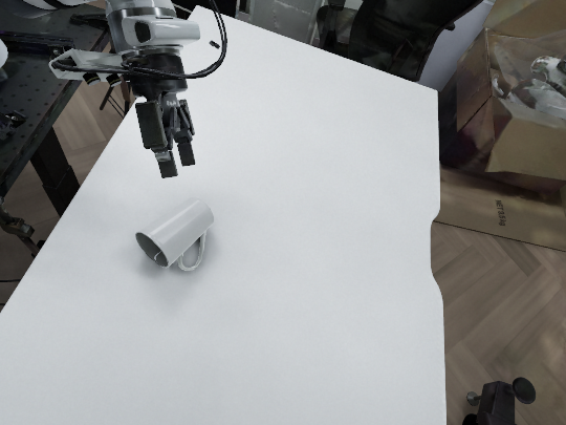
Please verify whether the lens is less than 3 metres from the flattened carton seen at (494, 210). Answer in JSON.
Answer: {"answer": true}
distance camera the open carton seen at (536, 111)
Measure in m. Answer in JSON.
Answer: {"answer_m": 1.67}
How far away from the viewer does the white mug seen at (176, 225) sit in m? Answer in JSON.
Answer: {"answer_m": 0.71}
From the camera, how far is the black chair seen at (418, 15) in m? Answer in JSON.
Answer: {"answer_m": 1.38}
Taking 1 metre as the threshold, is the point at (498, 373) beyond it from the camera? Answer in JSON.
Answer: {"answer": true}
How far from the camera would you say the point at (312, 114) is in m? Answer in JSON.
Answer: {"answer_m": 1.03}
